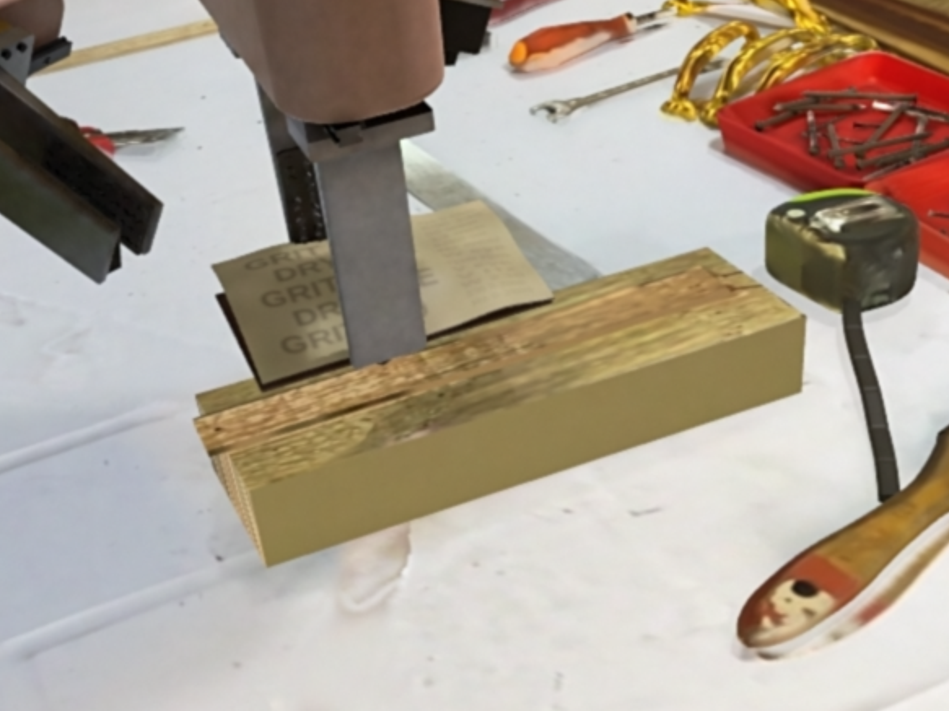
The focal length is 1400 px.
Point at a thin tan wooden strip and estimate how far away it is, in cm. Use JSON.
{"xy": [516, 337], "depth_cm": 52.4}
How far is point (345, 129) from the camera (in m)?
0.373
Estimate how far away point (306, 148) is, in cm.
39.1
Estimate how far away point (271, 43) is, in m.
0.368
